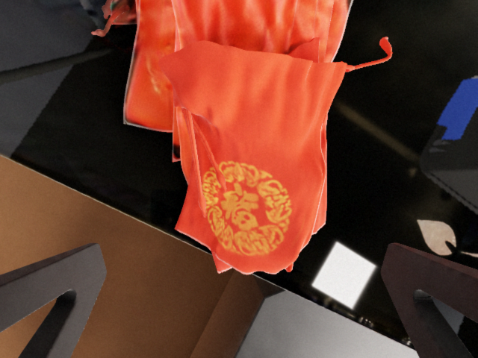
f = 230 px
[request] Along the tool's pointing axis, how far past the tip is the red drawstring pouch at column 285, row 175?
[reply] 5.9 centimeters
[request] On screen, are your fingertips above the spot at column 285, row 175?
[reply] No
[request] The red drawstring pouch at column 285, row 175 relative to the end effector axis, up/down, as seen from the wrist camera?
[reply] Up by 0.9 centimeters
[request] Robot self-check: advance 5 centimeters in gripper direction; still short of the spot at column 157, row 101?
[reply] Yes
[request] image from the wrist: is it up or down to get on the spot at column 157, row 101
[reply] Up
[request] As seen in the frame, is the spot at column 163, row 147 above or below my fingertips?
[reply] Above
